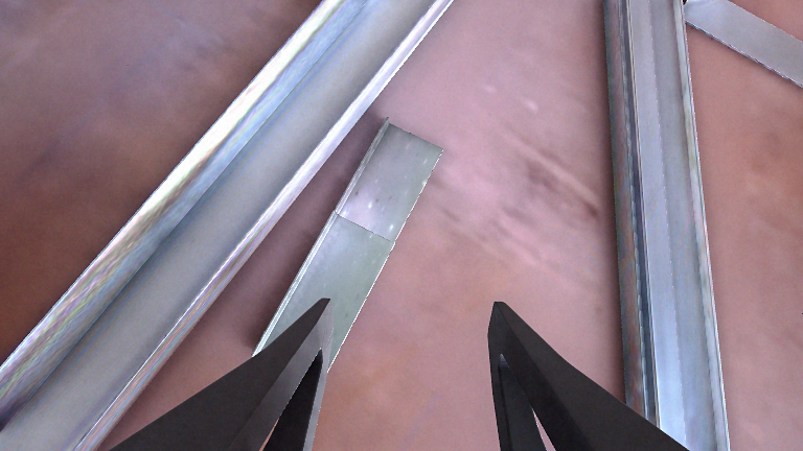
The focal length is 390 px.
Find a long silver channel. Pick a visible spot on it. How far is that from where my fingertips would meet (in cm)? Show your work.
Where the fingertips would meet: pixel (410, 316), depth ≈ 11.7 cm
Long silver channel: pixel (200, 244), depth ≈ 19.0 cm
Forward = object depth - fingertip depth = 19.0 - 11.7 = 7.3 cm
Right of the fingertips ≈ -10.2 cm
Down from the fingertips ≈ -1.8 cm
Distance = √(forward² + right² + down²) = √(7.3² + (-10.2)² + (-1.8)²) = 12.7 cm
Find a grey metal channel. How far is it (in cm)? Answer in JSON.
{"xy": [680, 326], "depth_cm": 18.5}
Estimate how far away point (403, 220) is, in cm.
19.4
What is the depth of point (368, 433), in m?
0.175
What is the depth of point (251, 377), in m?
0.073
